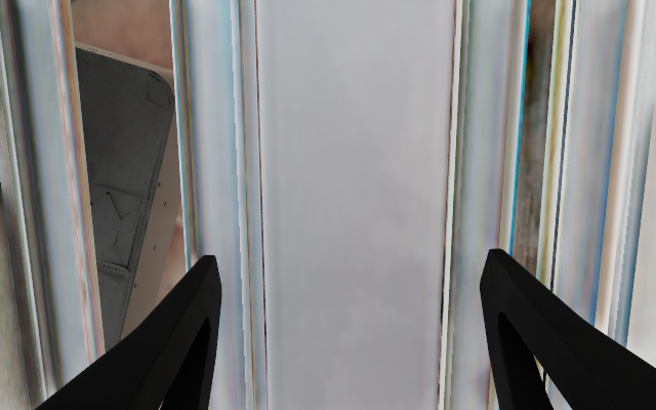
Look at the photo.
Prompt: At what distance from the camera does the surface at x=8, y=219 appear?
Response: 14.1cm

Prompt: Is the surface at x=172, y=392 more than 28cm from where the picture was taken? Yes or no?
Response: no

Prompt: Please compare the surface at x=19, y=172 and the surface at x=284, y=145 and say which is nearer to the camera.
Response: the surface at x=284, y=145

